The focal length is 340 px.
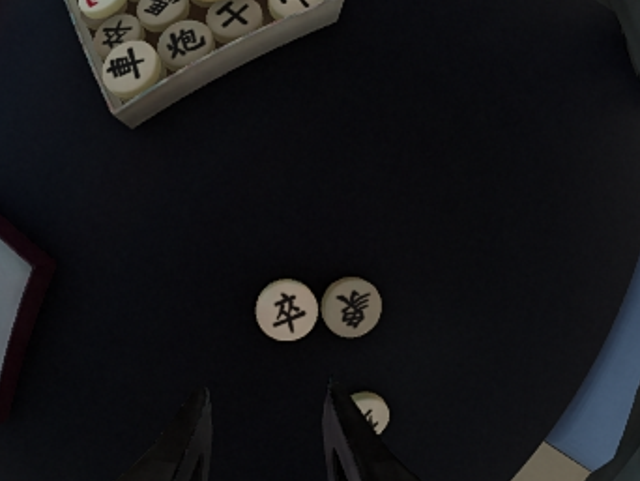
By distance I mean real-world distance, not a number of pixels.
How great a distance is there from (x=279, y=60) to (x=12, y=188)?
6.21 inches

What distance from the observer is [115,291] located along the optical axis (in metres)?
0.14

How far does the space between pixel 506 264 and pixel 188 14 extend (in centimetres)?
21.0

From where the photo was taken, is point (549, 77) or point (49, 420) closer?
point (49, 420)

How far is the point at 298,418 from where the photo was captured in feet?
0.51

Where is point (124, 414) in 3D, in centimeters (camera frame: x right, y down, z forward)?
(-9.8, 9.4, 14.0)

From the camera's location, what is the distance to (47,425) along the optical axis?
0.13 m

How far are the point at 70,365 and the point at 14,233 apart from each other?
7.6 cm

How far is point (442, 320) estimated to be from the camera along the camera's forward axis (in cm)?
16.3

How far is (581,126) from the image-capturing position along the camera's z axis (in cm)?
17.7

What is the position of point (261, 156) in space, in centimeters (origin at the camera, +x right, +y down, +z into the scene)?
(-2.6, -3.7, 14.6)

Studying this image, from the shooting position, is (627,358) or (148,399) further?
(627,358)

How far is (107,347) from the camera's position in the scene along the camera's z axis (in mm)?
138

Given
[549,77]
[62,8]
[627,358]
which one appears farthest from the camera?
[627,358]

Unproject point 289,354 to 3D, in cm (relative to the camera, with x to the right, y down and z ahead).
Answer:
(-1.3, 5.3, 15.2)

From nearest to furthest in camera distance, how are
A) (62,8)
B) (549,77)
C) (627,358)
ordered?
(62,8)
(549,77)
(627,358)

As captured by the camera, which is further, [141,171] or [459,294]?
[459,294]

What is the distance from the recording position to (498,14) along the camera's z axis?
0.16m

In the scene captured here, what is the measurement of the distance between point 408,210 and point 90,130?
0.525 ft

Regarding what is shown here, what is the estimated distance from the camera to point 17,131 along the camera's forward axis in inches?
4.87

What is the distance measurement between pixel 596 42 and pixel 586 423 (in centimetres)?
76.8

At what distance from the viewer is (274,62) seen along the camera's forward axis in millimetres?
145

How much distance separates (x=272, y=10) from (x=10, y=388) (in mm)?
248
